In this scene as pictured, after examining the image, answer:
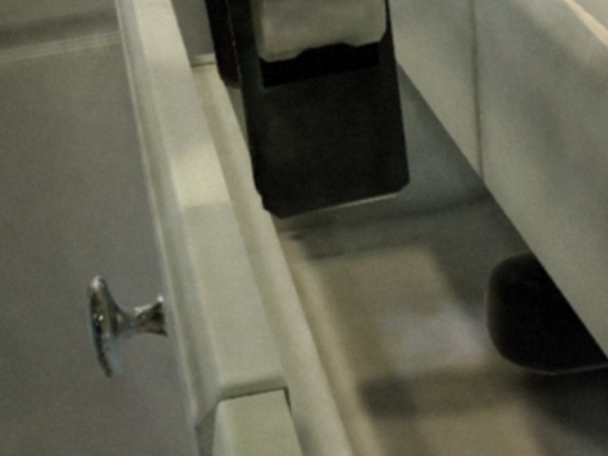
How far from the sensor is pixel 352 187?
0.698 ft

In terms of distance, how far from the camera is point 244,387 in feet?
0.836

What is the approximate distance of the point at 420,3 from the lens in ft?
1.087

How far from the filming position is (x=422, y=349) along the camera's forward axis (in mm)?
499

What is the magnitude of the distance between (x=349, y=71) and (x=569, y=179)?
0.053m

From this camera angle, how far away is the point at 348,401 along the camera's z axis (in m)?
0.476

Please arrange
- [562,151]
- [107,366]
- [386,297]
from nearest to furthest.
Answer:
[562,151] → [107,366] → [386,297]

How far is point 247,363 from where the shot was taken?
26.2 cm

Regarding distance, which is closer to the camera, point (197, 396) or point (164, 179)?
point (197, 396)

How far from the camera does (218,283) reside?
0.951 feet

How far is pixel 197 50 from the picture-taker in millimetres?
1240

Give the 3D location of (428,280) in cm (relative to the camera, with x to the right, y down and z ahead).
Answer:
(4.5, 1.9, 54.2)

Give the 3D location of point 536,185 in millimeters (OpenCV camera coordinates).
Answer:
(41, -7, 262)

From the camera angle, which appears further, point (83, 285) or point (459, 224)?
point (83, 285)

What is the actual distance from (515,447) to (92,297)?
13.2cm

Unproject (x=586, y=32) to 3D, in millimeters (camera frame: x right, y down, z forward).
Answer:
(43, -30, 228)

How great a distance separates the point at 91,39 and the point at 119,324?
0.817 metres

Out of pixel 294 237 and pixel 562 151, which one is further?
pixel 294 237

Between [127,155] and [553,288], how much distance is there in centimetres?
85.1

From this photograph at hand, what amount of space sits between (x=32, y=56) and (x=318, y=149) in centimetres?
103.6

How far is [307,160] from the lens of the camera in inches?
8.25

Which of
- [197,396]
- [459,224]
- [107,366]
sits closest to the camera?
[197,396]

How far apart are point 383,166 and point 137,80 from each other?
222 mm
